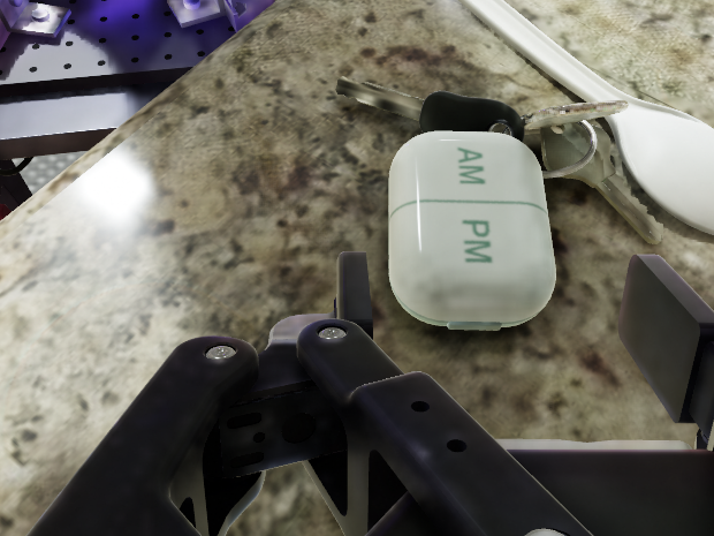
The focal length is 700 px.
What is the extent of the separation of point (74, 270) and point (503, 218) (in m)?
0.12

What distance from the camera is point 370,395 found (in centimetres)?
9.5

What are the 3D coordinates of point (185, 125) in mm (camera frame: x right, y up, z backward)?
(-55, 46, -229)

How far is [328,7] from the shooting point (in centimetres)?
25.9

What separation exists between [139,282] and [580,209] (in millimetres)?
132

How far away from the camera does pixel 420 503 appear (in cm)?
8.3

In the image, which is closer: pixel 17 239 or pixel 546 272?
pixel 546 272

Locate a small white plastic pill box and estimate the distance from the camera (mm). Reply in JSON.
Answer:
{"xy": [452, 188], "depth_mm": 189}

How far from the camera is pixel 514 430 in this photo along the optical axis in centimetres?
17.7

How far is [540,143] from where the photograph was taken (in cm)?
22.6

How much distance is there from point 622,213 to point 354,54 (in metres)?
0.11

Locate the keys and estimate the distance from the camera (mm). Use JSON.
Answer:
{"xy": [592, 159], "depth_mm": 215}

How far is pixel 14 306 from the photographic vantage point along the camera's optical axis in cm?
19.4

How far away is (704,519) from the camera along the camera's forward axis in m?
0.08

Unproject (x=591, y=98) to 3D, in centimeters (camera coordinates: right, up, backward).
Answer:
(7.7, 5.5, -22.8)

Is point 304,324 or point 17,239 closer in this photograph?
point 304,324

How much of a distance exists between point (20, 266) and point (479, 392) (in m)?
0.13

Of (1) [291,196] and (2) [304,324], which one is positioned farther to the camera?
(1) [291,196]

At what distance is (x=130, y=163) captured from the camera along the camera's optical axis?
220 millimetres
